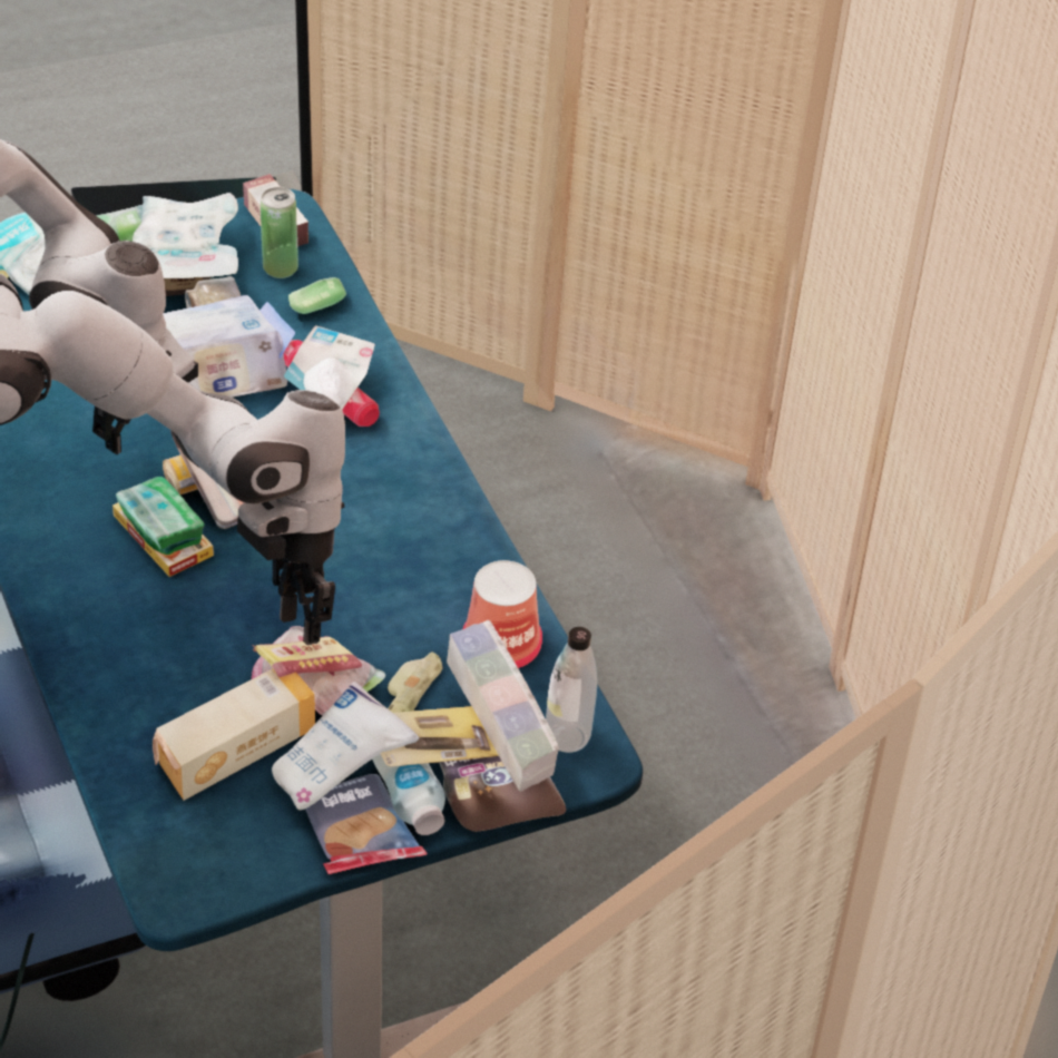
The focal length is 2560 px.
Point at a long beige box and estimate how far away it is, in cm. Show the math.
Location: (206, 733)
Edge pixels: (162, 768), (310, 688)
Size in the image = √((310 - 162)² + (768 - 688)²) = 168 px
True size ≈ 22.0 cm
Depth = focal length × true size / size in the image = 2560 × 22.0 / 168 = 335.2 cm
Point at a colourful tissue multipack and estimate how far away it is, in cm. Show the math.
Location: (468, 652)
Edge pixels: (479, 717), (529, 689)
Size in the image = √((529 - 479)² + (717 - 689)²) = 57 px
True size ≈ 7.9 cm
Depth = focal length × true size / size in the image = 2560 × 7.9 / 57 = 354.8 cm
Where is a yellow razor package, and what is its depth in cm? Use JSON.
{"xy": [444, 744], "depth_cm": 340.1}
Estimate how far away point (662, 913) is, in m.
2.268
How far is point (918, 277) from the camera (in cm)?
397.7
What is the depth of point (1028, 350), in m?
3.524
